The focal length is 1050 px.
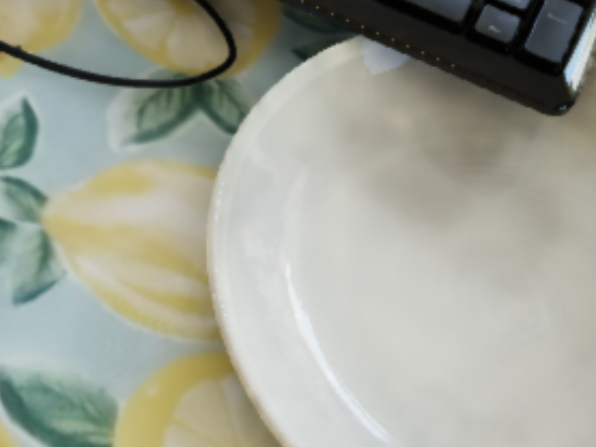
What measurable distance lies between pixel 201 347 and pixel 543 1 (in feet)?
0.610

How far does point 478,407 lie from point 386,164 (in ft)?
0.320

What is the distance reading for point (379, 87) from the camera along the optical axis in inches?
15.66

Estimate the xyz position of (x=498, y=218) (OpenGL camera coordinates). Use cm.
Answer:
(7.3, 0.2, -39.2)

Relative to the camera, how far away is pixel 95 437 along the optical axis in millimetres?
321

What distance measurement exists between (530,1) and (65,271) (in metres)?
0.200

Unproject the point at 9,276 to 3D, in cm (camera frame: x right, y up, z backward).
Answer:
(-9.6, -1.8, -34.5)

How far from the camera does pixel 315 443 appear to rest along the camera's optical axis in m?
0.309

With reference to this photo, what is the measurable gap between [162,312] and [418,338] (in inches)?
3.42

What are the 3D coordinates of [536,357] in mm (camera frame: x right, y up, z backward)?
(82, -46, -363)

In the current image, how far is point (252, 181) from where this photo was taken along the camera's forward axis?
1.171 feet

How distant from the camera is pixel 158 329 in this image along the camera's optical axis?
0.346 m

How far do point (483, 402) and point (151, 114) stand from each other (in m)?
0.160

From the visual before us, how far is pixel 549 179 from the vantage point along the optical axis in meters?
0.406

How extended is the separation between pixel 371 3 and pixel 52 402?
186mm

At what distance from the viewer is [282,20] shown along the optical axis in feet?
1.430

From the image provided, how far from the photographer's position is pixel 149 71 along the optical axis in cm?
40.6

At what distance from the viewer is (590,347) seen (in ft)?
1.214
